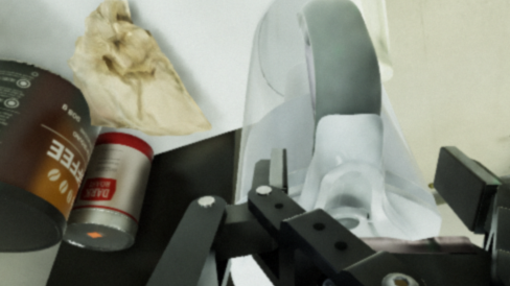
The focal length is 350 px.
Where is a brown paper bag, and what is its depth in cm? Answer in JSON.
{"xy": [151, 103], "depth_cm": 37.5}
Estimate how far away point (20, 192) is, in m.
0.332
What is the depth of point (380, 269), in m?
0.073
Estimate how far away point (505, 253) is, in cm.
7.8
